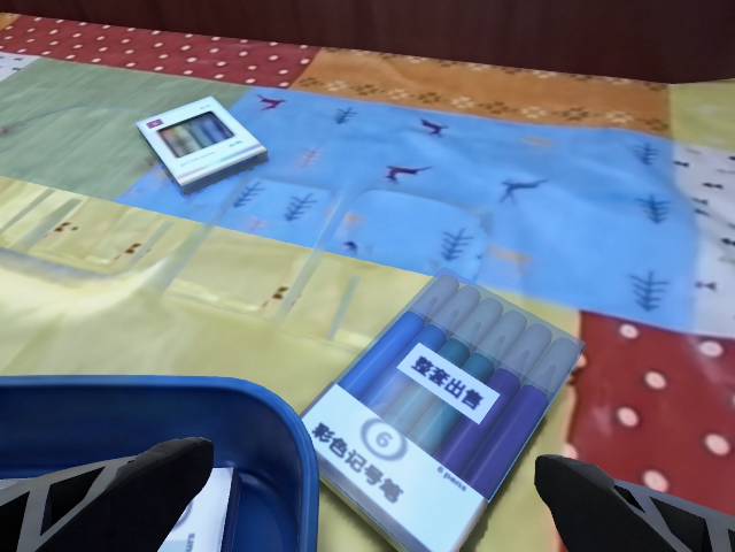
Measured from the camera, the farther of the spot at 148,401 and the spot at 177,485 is the spot at 148,401.
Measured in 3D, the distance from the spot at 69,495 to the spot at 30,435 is 17.6 cm.
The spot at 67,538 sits 6.7 cm from the camera.
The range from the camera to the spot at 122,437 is 21.9 cm.
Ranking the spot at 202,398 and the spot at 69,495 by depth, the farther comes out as the spot at 202,398.
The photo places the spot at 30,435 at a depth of 22.0 cm.
